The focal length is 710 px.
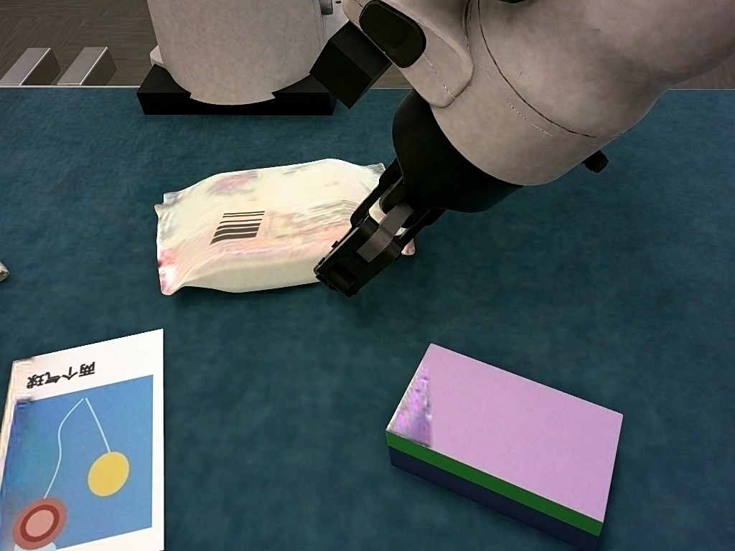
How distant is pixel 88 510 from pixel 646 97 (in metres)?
0.333

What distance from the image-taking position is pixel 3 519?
1.229ft

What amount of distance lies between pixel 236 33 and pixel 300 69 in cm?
6.3

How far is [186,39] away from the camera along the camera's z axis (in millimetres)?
574

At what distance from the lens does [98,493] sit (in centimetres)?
37.9

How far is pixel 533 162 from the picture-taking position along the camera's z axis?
0.994 ft

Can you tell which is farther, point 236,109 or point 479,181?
point 236,109

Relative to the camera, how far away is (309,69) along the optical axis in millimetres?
602

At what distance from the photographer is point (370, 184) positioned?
1.649 feet

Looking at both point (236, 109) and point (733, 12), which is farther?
point (236, 109)

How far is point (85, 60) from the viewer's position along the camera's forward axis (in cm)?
77.6

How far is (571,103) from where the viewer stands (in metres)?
0.269

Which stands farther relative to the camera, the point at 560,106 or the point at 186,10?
the point at 186,10

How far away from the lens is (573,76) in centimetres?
26.1

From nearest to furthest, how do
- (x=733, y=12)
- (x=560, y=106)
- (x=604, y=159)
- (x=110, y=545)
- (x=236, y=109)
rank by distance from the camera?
1. (x=733, y=12)
2. (x=560, y=106)
3. (x=604, y=159)
4. (x=110, y=545)
5. (x=236, y=109)

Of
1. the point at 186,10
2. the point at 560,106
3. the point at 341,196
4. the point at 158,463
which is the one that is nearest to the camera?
the point at 560,106

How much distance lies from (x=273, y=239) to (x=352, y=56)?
0.548 feet

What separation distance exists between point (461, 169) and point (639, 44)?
0.356 feet

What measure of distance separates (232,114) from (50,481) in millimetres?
344

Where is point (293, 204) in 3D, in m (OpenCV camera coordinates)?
(-0.049, -0.047, 0.472)

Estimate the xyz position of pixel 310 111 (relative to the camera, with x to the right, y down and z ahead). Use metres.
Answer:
(-0.048, -0.139, 0.600)

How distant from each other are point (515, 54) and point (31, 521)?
13.05 inches

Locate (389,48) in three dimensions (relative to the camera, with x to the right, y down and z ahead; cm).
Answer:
(0.9, -9.8, 30.8)
